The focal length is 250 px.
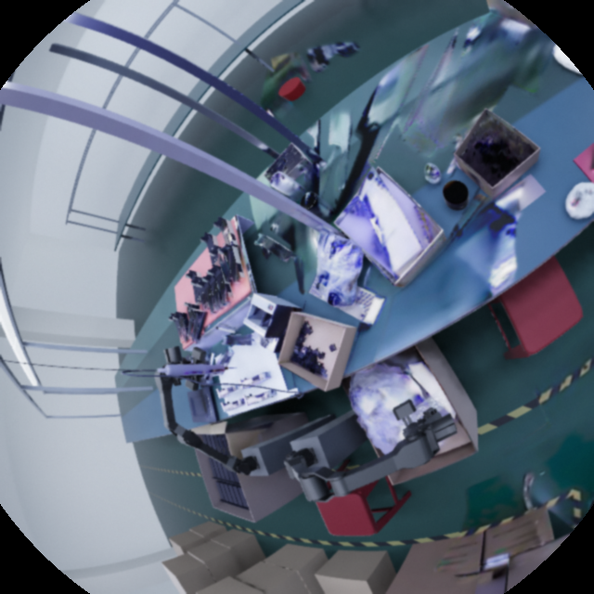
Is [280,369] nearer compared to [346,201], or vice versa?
[346,201]

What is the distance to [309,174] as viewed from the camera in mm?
950

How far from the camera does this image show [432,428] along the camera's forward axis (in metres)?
0.460

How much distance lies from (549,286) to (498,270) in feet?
1.047

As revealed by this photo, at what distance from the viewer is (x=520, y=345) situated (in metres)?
0.616

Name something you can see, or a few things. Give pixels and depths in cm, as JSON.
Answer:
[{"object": "brown cardboard box", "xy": [329, 380], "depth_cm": 70.1}, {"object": "red stool", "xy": [535, 312], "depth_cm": 55.7}]

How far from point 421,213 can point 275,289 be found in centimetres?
61.0

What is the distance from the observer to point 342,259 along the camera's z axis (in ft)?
2.213

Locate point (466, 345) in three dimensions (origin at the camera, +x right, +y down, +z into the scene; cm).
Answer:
(85.4, 24.6, 104.1)

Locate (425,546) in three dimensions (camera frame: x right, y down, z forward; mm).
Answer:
(796, 1543, 832)

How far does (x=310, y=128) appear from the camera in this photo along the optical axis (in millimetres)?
985

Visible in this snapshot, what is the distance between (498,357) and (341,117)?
1.347m

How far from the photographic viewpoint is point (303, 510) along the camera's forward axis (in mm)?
1458

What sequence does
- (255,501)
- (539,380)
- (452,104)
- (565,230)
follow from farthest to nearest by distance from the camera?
(255,501) > (539,380) > (452,104) > (565,230)

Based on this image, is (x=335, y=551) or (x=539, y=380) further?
(x=335, y=551)

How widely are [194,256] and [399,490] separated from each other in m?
1.935

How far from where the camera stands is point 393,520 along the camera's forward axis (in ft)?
3.452

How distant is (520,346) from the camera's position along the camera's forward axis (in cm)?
61.9
